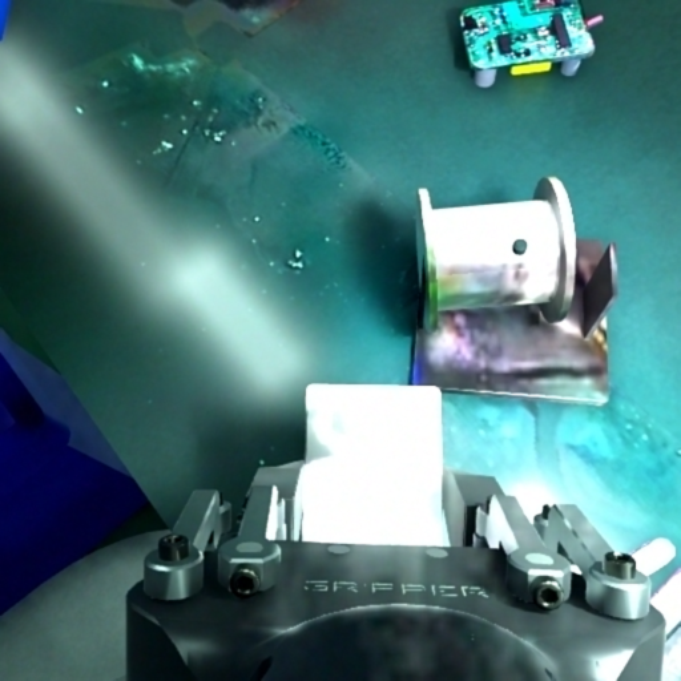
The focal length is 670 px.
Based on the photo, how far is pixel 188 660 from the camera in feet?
0.337

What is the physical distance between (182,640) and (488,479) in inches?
4.42

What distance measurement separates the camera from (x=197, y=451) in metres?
0.300

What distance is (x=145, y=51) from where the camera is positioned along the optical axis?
394mm

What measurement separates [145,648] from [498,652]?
0.193 feet

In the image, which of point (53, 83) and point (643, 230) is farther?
point (53, 83)

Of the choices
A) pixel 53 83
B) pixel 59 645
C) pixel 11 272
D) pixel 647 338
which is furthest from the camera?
pixel 59 645

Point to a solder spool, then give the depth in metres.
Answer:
(503, 291), 0.265 metres

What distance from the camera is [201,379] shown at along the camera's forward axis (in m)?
0.313

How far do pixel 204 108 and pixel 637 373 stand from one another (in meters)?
0.264

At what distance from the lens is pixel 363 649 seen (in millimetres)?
80

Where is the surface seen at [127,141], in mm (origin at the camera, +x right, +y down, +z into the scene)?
(-118, -109, 370)

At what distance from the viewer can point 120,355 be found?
1.053 ft

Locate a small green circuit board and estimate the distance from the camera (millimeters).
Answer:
(535,33), 347 millimeters

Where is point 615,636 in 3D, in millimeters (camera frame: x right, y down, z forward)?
(44, 47, 107)

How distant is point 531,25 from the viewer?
13.75 inches

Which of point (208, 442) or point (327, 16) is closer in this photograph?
point (208, 442)

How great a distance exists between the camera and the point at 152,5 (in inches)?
16.04

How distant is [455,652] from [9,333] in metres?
1.221
